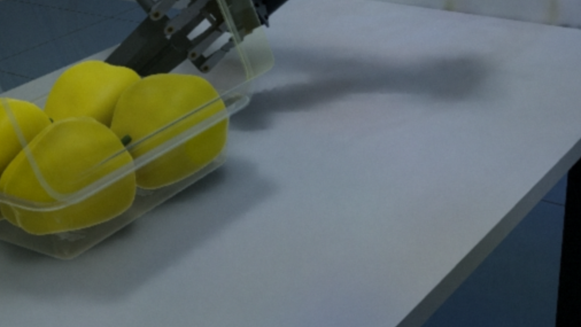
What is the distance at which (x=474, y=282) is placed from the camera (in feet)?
6.278

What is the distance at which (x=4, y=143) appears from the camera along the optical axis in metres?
0.646

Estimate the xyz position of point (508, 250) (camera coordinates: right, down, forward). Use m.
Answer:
(0.452, 0.181, 2.015)

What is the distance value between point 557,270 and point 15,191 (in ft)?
4.975

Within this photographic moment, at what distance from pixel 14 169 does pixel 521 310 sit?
1373 millimetres

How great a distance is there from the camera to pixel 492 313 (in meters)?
1.816

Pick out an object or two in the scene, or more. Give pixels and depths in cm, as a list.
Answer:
- clear plastic box (180, 65): 60.2 cm

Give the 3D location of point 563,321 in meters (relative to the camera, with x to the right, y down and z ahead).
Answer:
(0.292, 0.170, 1.039)

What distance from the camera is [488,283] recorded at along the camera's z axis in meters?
1.907

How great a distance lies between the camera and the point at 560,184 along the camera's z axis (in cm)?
226.9

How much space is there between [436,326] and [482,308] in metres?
0.107

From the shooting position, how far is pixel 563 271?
3.327ft

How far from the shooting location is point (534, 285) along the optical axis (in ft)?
6.215

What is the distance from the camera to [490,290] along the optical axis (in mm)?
1885
